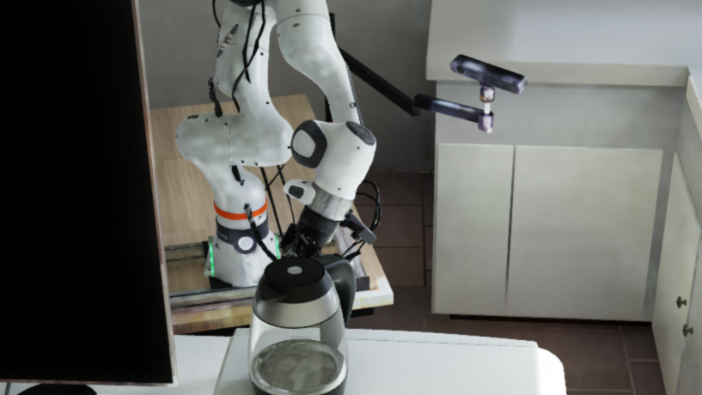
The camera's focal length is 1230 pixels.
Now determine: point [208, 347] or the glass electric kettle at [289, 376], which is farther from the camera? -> Ranking point [208, 347] and the glass electric kettle at [289, 376] by depth, the farther comes out as point [208, 347].
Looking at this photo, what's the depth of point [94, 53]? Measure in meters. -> The camera is separated from point [94, 53] by 1.49 m.
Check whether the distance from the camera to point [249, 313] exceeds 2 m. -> yes
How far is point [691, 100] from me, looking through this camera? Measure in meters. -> The camera is separated from point [691, 100] by 3.32 m.
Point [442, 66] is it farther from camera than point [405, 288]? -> no
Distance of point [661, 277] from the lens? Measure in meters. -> The depth at point [661, 277] is 3.72 m.
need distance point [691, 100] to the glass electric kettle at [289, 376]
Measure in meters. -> Straight-line distance, point [691, 100] to the glass electric kettle at [289, 376]: 1.85 m.
